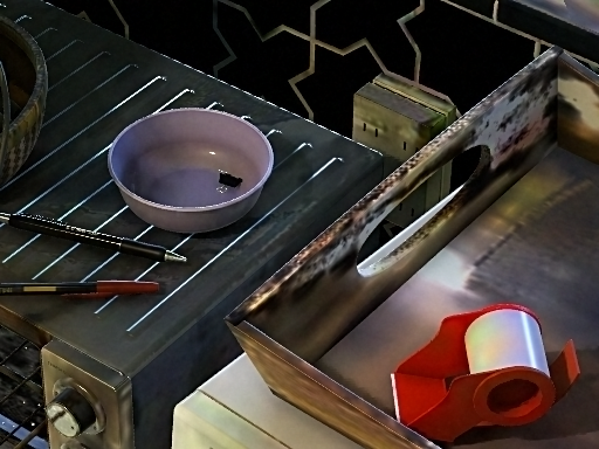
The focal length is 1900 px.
What's the depth to the lilac bowl located at [162, 170]? Tell me briefly.
Close to 1.40 m.
Is the small binder clip located at [225, 178] in front of the packing tape holder located at [494, 332], as seen from the camera?
No
Please determine how far apart the spot at pixel [2, 426] and the pen located at [81, 234] are. Answer in a sentence.
I'd say 0.21 m.
Let me know whether the spot at pixel [256, 443] is farther from the camera than 0.6 m.
Yes
Checking: how far is the pen located at [81, 234] from my camera right now? Answer in a sentence.
Its depth is about 1.33 m.
Check: the spot at pixel [2, 426] nearer than 3 m to camera?
Yes
Distance of the spot at pixel [274, 356] from the lens? Tell me briefly.
Approximately 1.10 m.
Give me the range from the camera to the wire rack located at [33, 434]. Tell me briefly.
About 1.33 m.
